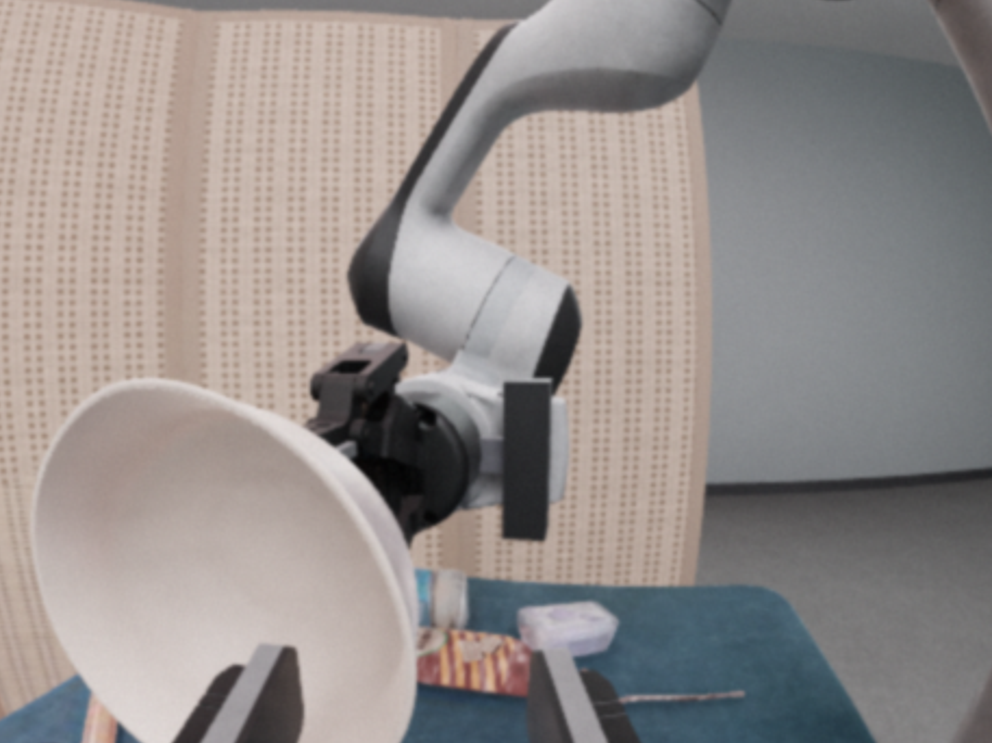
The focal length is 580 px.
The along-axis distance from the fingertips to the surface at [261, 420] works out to 2.1cm.
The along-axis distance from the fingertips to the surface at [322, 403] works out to 12.8cm.
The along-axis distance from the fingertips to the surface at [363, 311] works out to 33.2cm.
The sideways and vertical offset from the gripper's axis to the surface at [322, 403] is 4.1cm to the left and 4.1cm up.
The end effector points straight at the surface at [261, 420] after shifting 3.2cm to the left and 5.3cm up.
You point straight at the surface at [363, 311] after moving 5.2cm to the left and 8.0cm up.
